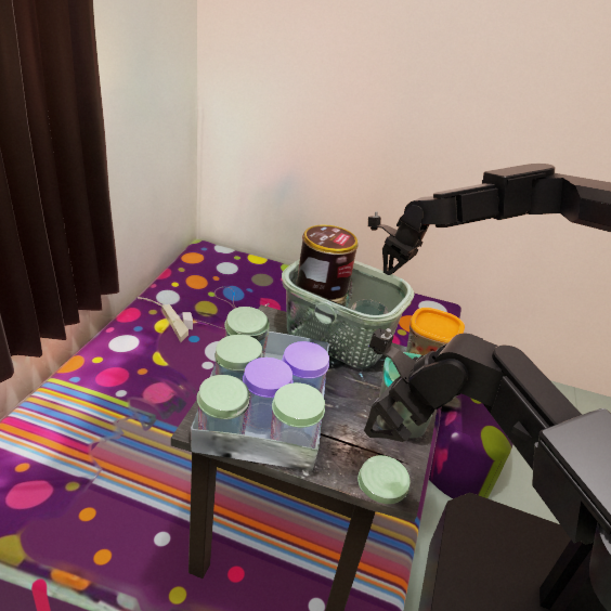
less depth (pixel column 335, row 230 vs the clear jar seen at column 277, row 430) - The clear jar seen at column 277, row 430.
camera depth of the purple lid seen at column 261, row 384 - 103 cm.
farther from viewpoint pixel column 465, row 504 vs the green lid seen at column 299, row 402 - Pixel column 465, row 504.
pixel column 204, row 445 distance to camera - 102 cm.
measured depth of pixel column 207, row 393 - 100 cm.
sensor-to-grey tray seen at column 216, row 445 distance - 102 cm.
